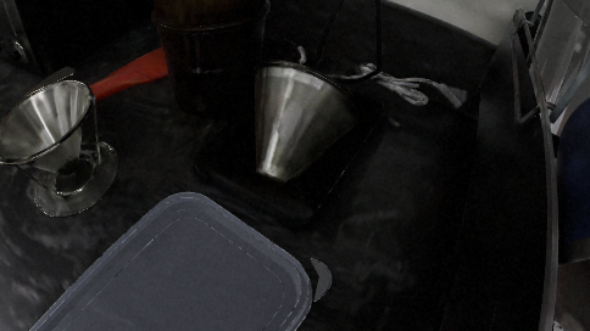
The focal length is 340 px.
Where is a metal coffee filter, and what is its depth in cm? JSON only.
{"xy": [309, 108], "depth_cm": 25.7}
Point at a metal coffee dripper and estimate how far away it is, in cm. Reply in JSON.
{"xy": [49, 135], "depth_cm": 26.6}
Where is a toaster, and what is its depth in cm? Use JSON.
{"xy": [65, 23], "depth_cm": 35.2}
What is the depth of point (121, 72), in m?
0.39
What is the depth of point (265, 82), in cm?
26.6
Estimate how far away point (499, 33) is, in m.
0.32
